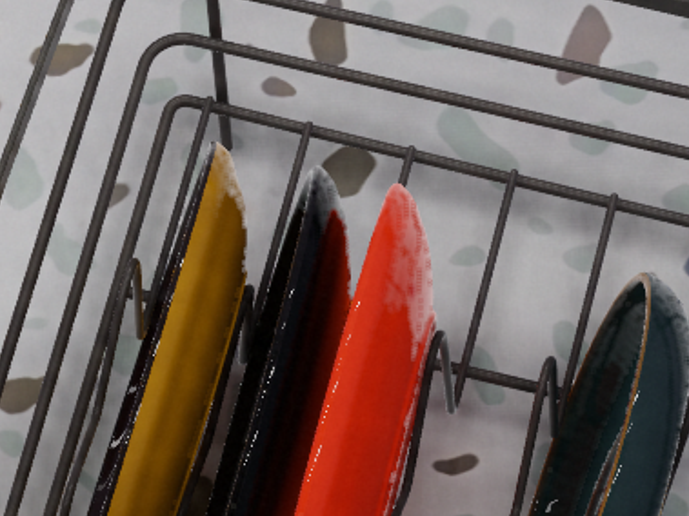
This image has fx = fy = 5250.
Question: How far away does the wire dish rack at [548, 386] sit from the point where this was shot (meters)?
Answer: 1.43 metres

Question: In three-dimensional space, how far apart are the surface at [584, 100] and the dark teal plate at [593, 491] (meters)?
Answer: 0.14 metres

Question: Find the distance between the dark teal plate at [593, 491] and the camera. Measure in meters.
Answer: 1.44 metres

Question: How much distance separates the camera from the surface at [266, 382] (meters)?
Answer: 1.33 metres

Question: Give the depth of the surface at [666, 188] relative to the camera. Measure in meters.
Answer: 1.52 metres

Question: What's the depth of the surface at [237, 287] in this frame (meters)?
Answer: 1.38 metres

